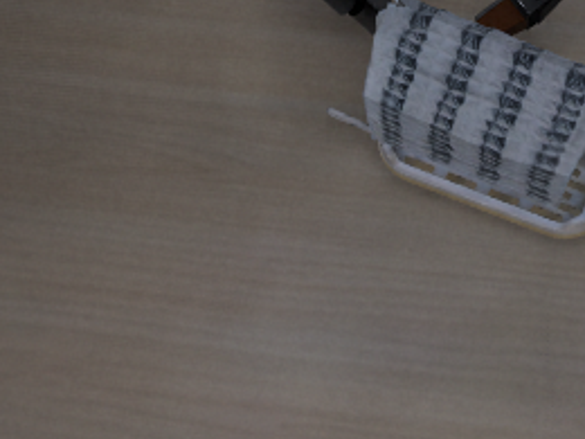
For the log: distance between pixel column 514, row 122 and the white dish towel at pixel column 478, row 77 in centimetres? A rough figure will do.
~4 centimetres
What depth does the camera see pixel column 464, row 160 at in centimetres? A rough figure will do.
~94 centimetres
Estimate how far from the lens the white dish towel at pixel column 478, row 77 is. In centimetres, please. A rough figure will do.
~87 centimetres
